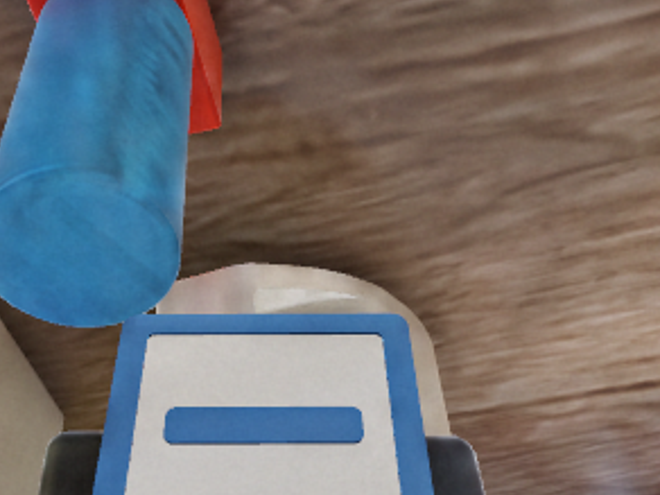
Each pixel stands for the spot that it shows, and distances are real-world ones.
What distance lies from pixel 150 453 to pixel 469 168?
0.557 feet

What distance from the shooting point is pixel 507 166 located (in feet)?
0.808

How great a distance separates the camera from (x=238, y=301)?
8.53 inches

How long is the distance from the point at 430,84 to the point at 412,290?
6.6cm

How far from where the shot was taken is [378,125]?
23.5 cm

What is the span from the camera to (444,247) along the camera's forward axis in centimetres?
26.3

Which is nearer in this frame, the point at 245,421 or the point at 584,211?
the point at 245,421

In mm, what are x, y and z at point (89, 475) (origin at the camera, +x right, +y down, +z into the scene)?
(-22, 21, 89)

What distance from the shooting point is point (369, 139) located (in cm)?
23.8

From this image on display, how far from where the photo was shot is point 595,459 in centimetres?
32.9

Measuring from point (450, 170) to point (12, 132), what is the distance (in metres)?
0.130

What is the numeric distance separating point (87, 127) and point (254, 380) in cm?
5.6

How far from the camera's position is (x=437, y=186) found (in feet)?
0.817

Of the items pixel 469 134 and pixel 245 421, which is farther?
pixel 469 134

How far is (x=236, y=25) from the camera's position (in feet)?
0.704

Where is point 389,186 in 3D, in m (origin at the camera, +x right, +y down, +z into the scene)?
(0.014, -0.015, 0.248)
